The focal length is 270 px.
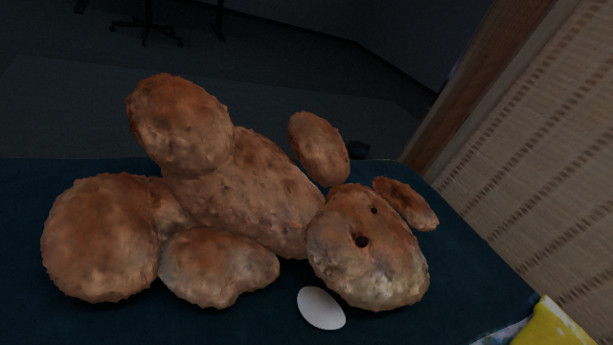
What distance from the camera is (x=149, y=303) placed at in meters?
0.24

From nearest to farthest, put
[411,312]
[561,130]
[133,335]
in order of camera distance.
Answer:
[133,335]
[411,312]
[561,130]

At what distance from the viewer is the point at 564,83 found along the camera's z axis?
1.396 feet

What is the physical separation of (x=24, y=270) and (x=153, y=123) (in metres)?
0.17

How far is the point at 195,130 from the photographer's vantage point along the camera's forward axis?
24.9 cm

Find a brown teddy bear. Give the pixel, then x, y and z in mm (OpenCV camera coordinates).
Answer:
(197, 218), at (-109, 47, 272)

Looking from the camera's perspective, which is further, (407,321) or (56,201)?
(407,321)

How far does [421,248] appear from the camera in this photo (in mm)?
408

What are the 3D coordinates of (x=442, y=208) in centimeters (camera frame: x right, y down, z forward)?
(25.7, 6.8, 51.1)

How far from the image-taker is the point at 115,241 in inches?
8.55

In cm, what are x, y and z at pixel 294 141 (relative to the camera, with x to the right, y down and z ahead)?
(-1.4, -3.6, 31.3)

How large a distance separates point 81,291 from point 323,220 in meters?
0.20

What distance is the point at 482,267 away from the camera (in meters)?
0.41

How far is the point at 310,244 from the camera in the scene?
26.0cm

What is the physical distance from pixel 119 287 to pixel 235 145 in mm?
157

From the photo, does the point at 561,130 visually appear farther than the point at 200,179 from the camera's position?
Yes

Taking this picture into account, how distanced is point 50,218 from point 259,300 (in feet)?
0.63

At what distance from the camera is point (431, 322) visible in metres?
0.32
